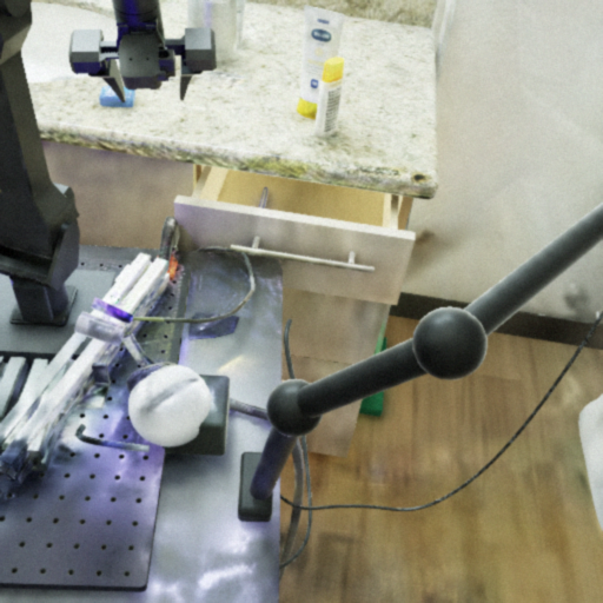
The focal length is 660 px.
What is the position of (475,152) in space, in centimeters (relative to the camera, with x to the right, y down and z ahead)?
(40.6, -34.8, 154.4)

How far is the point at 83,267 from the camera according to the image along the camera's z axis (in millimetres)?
913

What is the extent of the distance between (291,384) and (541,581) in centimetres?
119.9

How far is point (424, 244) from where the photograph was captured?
1.75m

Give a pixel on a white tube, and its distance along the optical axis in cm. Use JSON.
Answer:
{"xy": [329, 118], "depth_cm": 99.2}

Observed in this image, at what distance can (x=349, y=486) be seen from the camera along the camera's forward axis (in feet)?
5.06

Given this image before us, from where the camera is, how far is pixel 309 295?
1191 millimetres

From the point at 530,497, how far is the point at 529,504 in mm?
20

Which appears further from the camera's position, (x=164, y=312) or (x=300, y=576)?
(x=300, y=576)

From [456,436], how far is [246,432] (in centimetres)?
103.3

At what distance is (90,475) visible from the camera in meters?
0.69

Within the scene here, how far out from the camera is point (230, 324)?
87.7 cm

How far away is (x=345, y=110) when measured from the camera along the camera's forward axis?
108.0 centimetres

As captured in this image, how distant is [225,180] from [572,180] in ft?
2.85

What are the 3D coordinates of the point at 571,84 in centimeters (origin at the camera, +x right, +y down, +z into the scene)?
(57.4, -46.1, 140.1)

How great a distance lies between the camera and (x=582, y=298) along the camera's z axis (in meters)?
1.81

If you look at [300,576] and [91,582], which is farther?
[300,576]

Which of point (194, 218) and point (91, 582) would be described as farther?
point (194, 218)
